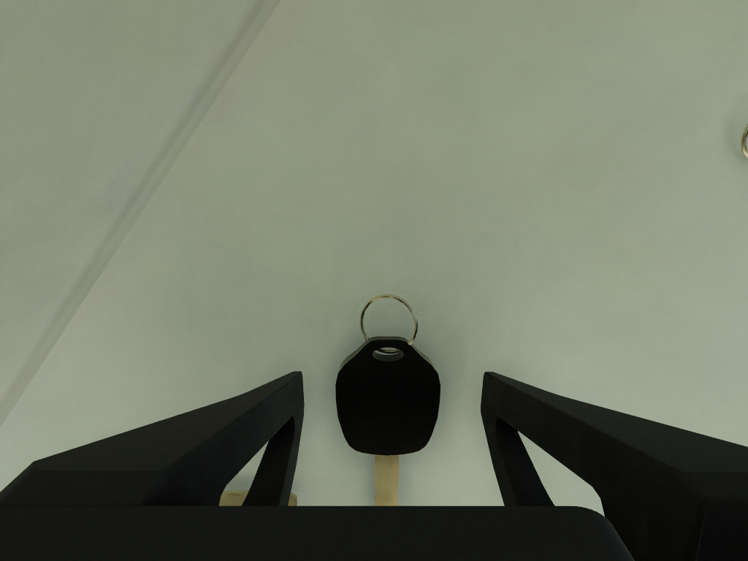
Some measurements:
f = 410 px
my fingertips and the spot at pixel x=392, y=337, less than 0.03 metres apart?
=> yes
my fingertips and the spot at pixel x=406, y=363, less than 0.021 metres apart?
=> yes
